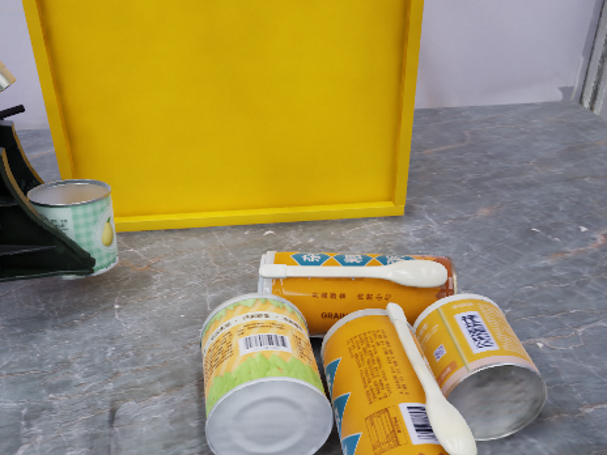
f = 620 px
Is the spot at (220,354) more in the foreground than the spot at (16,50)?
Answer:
yes
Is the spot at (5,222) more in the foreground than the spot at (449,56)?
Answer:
yes
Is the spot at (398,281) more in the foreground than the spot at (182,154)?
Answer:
yes
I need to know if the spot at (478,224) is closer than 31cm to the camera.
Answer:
no
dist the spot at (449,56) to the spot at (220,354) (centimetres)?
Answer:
75.7cm
